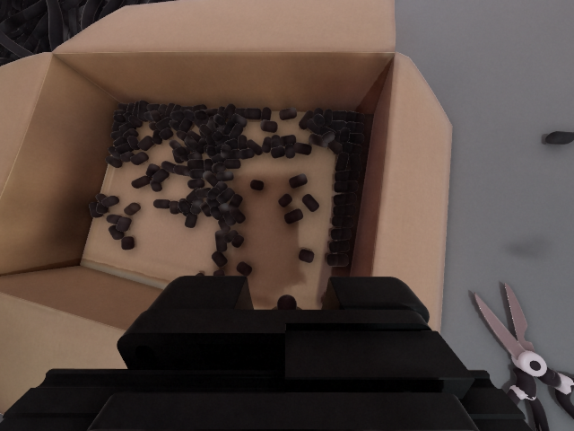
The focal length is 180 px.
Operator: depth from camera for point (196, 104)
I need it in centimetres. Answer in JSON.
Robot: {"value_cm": 31}
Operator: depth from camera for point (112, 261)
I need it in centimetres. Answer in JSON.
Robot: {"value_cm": 31}
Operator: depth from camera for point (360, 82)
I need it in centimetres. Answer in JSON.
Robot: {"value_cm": 22}
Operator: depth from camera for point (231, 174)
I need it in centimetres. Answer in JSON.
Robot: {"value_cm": 28}
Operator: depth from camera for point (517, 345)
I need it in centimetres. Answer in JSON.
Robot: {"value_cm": 22}
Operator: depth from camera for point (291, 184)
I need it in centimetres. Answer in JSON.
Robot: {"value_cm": 26}
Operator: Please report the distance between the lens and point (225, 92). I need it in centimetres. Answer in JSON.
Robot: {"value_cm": 27}
